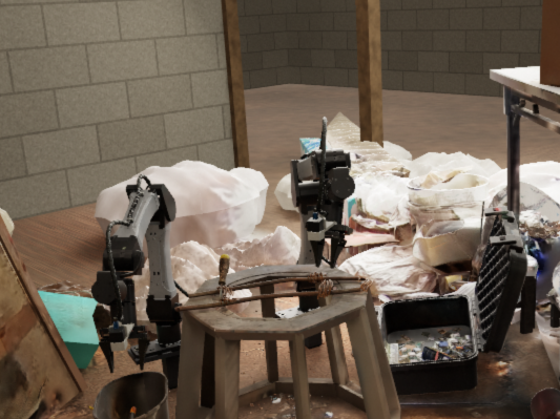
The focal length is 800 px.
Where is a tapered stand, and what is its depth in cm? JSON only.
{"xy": [223, 401], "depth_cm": 163.4}
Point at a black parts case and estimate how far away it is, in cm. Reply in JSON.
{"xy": [395, 315], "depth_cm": 232.3}
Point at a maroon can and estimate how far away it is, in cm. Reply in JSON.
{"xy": [547, 402], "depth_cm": 178.1}
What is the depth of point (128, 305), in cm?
178.3
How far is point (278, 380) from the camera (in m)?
2.084
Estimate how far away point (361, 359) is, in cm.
172.1
